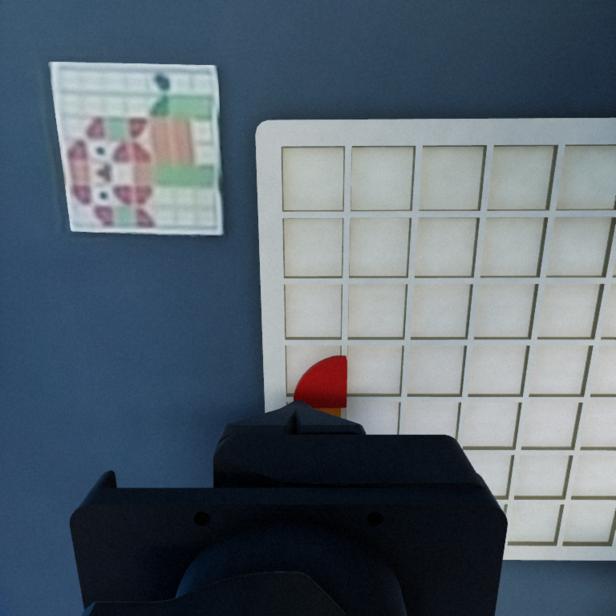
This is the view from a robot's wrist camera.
Report the depth value at the spot at (504,295). Answer in millimetres.
194
In this picture, how far from the camera is the red quarter circle tile seen at (330,372) in millimetres?
198
What is the distance between the camera and the pattern card seen at (167,154) in millimetres?
180
So how far is the pattern card seen at (167,154) from the red quarter circle tile seen at (330,372) in millimetres?
118
What distance separates the spot at (318,387) from the camera in millimetres?
200
